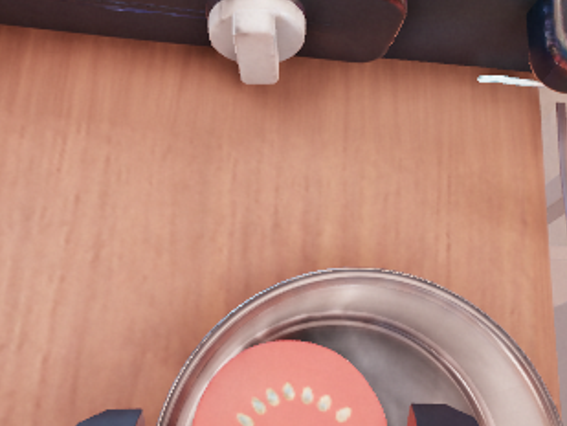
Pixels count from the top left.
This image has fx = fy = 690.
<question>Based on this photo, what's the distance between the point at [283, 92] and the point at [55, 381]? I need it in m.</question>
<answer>0.107</answer>
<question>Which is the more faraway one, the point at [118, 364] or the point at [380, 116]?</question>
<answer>point at [380, 116]</answer>
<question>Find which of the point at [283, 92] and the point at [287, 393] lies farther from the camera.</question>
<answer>point at [283, 92]</answer>
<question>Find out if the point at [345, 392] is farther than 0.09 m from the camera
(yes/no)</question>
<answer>yes</answer>
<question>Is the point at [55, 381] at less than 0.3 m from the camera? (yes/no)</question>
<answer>yes</answer>
